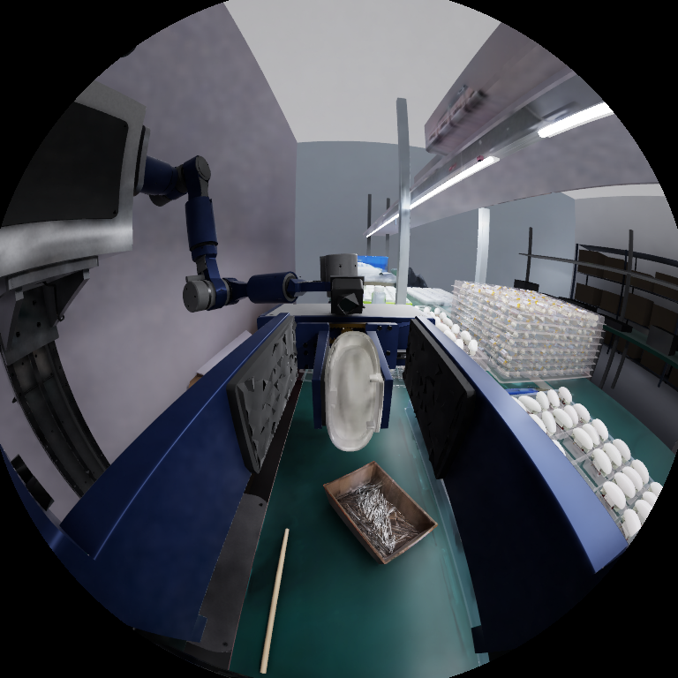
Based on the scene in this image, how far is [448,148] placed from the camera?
0.39 meters

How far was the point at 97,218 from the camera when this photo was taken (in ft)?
0.60

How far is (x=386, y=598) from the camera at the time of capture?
145 millimetres

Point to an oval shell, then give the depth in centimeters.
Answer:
(359, 362), 11.4 centimeters

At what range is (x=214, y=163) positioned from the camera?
3.710 ft

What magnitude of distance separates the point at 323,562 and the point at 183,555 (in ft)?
0.89

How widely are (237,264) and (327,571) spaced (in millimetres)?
1901

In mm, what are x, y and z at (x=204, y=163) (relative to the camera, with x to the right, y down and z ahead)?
(-320, -416, 417)

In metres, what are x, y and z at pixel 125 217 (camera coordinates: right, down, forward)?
(-0.323, -0.184, 0.240)

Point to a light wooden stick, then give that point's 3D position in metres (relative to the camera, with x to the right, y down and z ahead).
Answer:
(283,548), at (-0.062, 0.234, 0.199)

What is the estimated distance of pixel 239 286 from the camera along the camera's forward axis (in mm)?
480

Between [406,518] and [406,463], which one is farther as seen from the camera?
[406,463]

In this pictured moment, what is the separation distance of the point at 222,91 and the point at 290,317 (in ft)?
6.51

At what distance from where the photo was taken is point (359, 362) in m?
0.11

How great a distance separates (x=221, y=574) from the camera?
35.8 centimetres

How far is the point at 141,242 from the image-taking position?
0.72 metres

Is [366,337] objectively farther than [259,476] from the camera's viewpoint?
No

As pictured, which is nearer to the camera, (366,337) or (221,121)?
(366,337)

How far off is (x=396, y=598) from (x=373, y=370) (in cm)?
25.4
